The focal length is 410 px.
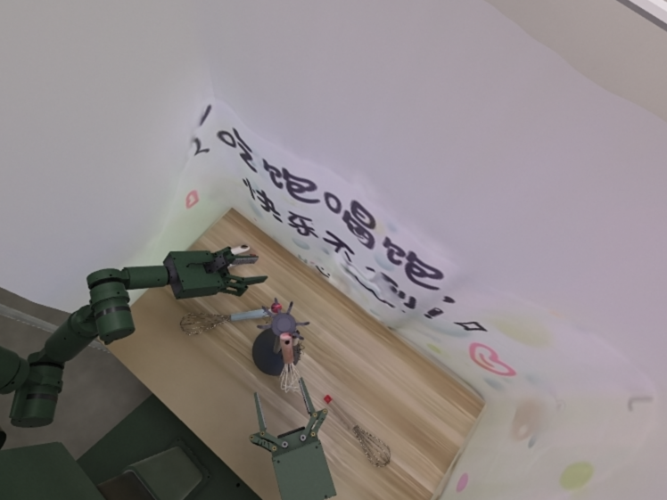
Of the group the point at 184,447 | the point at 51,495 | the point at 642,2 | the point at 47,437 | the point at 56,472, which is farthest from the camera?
the point at 47,437

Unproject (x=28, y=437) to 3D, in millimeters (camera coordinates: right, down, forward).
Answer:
(-1233, 758, 1653)

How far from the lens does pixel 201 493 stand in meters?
1.400

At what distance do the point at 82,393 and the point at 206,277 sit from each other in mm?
1314

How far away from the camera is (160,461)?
3.702 feet

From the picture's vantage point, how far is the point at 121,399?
175.0cm

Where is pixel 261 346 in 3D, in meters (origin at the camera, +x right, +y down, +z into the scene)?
(-0.211, 0.282, 1.199)

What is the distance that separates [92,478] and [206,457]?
36.9 cm

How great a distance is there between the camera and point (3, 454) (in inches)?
21.43

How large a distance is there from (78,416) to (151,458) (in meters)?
0.857

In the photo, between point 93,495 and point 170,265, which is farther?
point 170,265

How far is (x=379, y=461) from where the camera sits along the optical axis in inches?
43.01

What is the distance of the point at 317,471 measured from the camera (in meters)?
0.730

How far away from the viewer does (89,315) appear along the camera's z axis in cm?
72.2

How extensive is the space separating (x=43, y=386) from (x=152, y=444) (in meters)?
0.747

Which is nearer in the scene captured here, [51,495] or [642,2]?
[642,2]

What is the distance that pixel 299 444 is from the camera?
0.758 meters
